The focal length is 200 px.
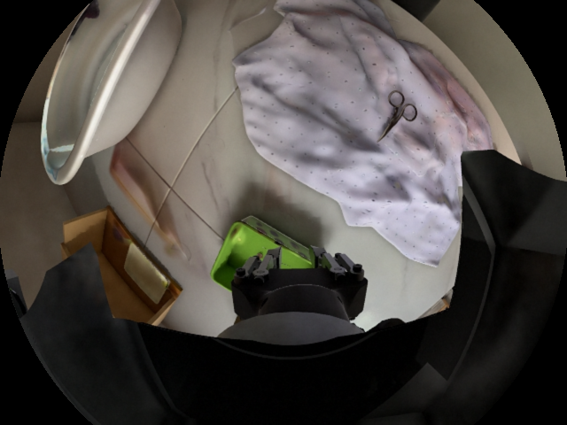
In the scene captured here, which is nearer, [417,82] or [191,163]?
[417,82]

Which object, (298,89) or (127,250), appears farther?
(127,250)

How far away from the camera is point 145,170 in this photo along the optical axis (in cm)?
32.9

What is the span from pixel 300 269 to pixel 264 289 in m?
0.04

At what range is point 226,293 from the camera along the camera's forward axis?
1.202 feet

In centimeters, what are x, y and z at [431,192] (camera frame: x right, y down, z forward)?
(20.9, -2.8, 22.2)

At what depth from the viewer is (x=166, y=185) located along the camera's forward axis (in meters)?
0.33

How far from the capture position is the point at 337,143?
0.25 metres

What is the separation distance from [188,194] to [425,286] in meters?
0.48

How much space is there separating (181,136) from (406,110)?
0.36 metres

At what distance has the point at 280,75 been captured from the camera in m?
0.23

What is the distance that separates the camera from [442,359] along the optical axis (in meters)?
0.01

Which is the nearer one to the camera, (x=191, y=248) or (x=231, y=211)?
(x=231, y=211)

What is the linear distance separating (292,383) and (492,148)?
0.44m

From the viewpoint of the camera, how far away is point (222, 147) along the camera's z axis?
0.29 metres

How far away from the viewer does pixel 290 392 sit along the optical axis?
0.01 metres

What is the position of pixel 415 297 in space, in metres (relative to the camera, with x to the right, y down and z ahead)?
(0.263, 0.168, 0.304)
